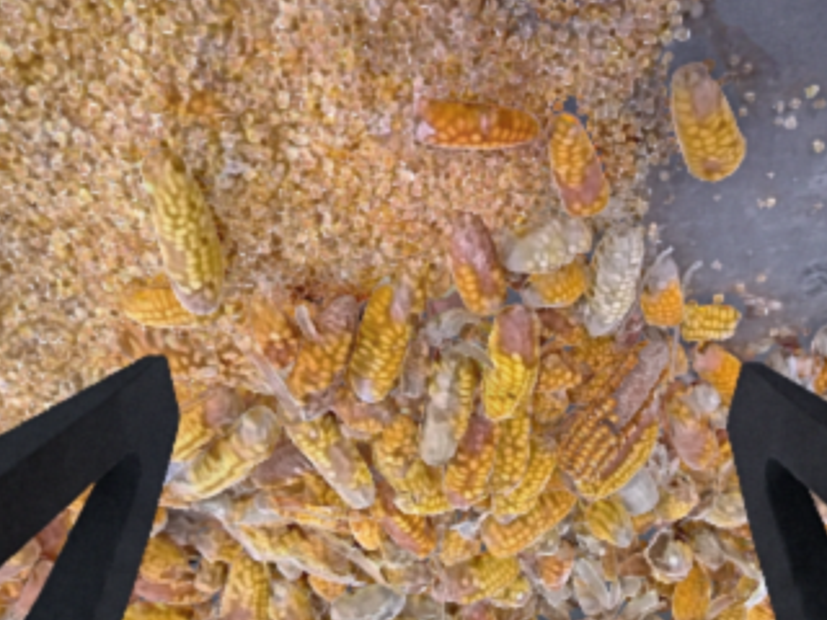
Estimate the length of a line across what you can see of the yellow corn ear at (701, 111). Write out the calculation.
Physical span ≈ 7.8 cm
Opposite edges: (686, 64), (724, 178)
Span in the image = √((724 - 686)² + (178 - 64)²) = 120 px
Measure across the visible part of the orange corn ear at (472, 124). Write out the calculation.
Physical span ≈ 8.2 cm
Opposite edges: (408, 119), (540, 131)
Span in the image = √((540 - 408)² + (131 - 119)²) = 133 px
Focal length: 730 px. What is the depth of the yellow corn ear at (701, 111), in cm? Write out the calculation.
Depth = focal length × physical span / span in the image = 730 × 7.8 / 120 = 47.5 cm
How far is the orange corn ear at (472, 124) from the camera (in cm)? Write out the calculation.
Depth = focal length × physical span / span in the image = 730 × 8.2 / 133 = 45.0 cm
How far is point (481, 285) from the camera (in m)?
0.491
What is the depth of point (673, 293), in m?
0.521
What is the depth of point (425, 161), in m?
0.469
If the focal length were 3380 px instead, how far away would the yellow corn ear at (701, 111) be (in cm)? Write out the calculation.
Depth = focal length × physical span / span in the image = 3380 × 7.8 / 120 = 219.7 cm
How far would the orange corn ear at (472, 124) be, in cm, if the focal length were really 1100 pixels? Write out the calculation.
Depth = focal length × physical span / span in the image = 1100 × 8.2 / 133 = 67.8 cm
